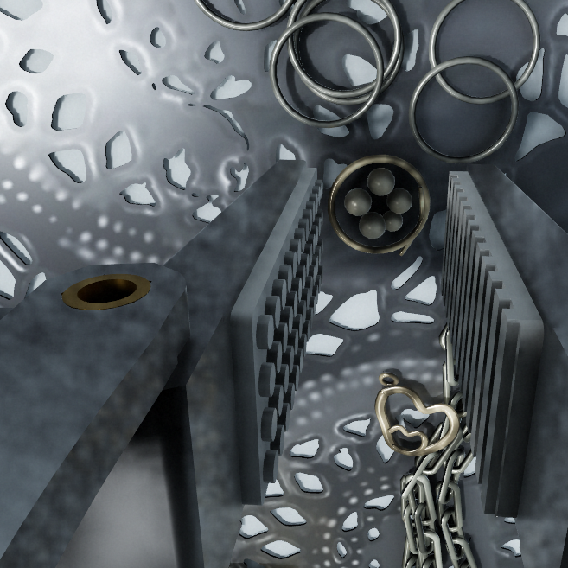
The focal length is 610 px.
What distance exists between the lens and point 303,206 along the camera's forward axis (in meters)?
0.086

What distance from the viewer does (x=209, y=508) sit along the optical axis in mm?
50

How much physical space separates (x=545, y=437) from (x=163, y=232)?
0.315 ft

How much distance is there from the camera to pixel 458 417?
13.8cm

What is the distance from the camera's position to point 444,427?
0.141 metres

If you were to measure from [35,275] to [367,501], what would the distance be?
0.315ft

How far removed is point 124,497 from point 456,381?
0.104 meters

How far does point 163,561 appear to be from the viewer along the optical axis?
4.9 centimetres

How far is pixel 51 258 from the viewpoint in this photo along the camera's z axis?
0.134 m

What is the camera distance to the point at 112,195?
0.128 m

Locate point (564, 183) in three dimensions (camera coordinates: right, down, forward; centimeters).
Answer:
(5.8, -2.1, 11.9)

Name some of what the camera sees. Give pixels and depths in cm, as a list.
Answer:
- hoop earring [379,223]: 12.0 cm
- open heart jewelry [388,430]: 14.3 cm

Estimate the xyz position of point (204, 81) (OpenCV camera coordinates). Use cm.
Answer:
(-1.5, -3.9, 11.7)

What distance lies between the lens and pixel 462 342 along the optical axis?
78mm

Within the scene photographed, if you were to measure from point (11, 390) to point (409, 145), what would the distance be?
9.8 centimetres
